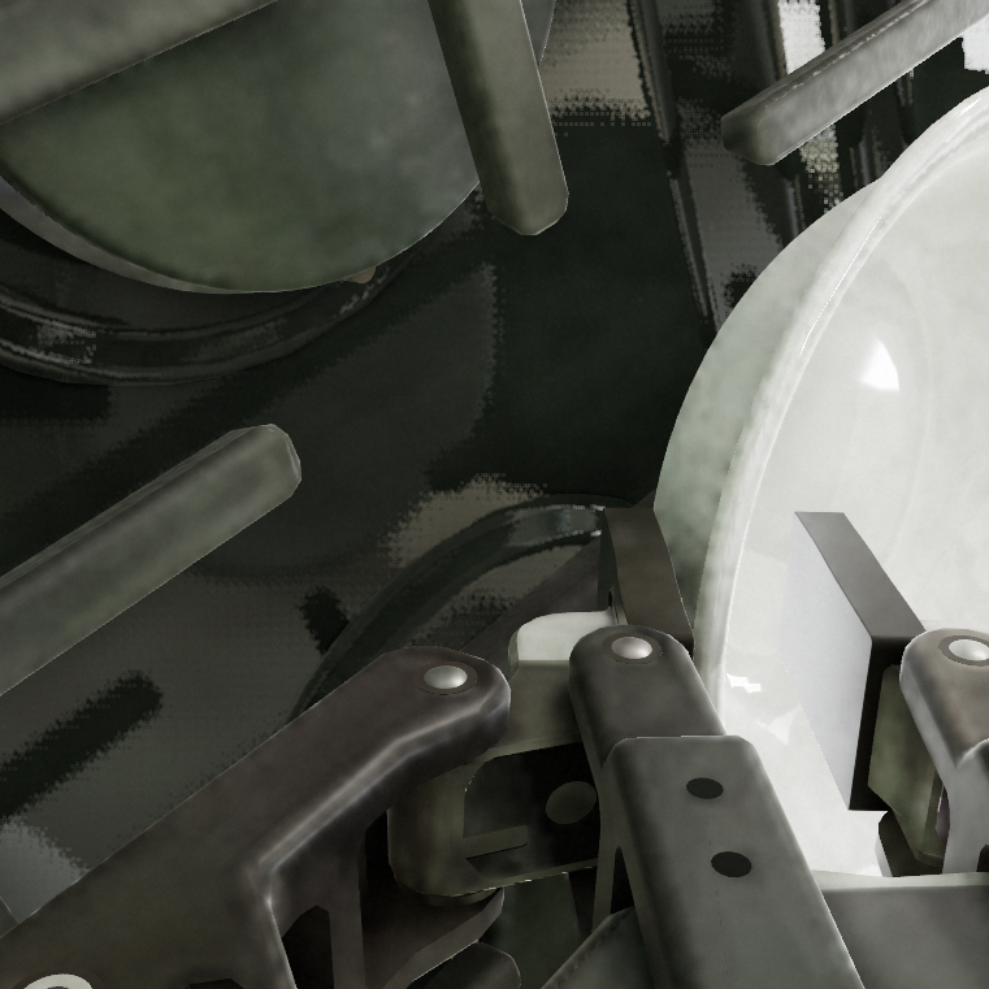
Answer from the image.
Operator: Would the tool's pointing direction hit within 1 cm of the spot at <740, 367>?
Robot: no
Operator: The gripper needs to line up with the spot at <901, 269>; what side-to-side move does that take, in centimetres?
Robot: 4.0 cm right, approximately.
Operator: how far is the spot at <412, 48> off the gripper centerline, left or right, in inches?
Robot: From here, 1.6 in left.
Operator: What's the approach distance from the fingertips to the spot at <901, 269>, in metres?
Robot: Still 0.062 m.
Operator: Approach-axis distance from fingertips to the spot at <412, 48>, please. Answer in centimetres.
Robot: Estimated 4.1 cm.
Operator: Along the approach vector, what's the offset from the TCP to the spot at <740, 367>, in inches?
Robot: About 0.3 in.
